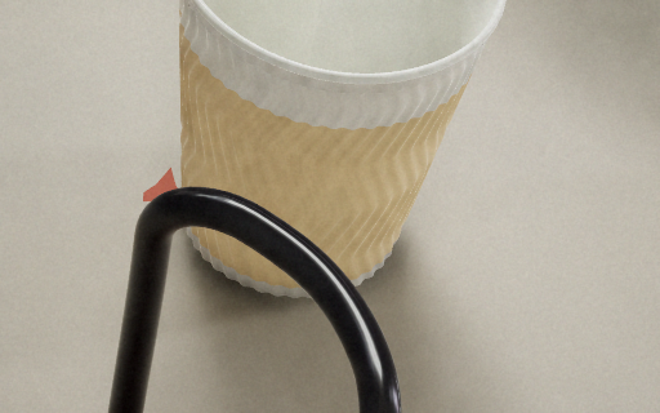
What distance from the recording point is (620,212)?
22.00 inches

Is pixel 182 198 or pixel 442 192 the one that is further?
pixel 442 192

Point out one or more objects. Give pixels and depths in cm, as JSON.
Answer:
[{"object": "black wire cup holder", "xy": [231, 209], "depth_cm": 34.7}]

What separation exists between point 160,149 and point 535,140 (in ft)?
0.319

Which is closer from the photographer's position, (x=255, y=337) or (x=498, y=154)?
(x=255, y=337)

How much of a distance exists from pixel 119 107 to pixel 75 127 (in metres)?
0.013

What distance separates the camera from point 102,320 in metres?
0.512

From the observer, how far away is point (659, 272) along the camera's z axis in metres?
0.547

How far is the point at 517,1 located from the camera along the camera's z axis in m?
0.605

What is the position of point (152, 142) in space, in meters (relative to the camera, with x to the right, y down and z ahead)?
(-0.044, -0.016, 0.551)

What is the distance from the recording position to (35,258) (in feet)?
1.710

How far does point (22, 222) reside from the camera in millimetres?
528

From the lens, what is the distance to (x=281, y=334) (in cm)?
51.7

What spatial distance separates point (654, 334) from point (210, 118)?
125mm

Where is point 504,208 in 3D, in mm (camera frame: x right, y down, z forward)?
(43, 0, 554)

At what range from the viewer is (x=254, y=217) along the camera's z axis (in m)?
0.346

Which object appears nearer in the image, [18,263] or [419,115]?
[419,115]
